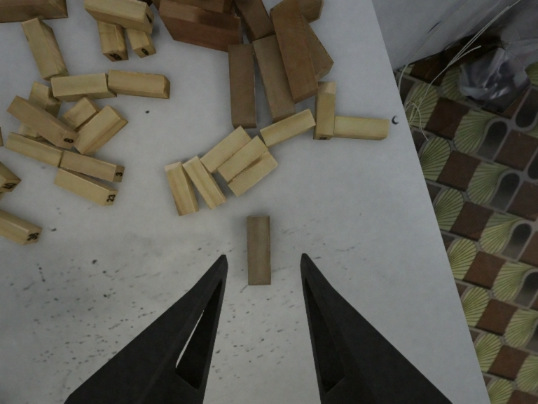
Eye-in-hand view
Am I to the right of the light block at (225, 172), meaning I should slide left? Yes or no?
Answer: yes
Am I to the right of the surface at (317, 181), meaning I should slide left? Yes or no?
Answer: no
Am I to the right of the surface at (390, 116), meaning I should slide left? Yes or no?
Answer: no
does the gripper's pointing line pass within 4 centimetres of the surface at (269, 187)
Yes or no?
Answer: yes
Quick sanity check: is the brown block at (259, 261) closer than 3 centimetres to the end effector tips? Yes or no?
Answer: no
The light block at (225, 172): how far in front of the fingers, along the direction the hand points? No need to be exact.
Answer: 7 centimetres
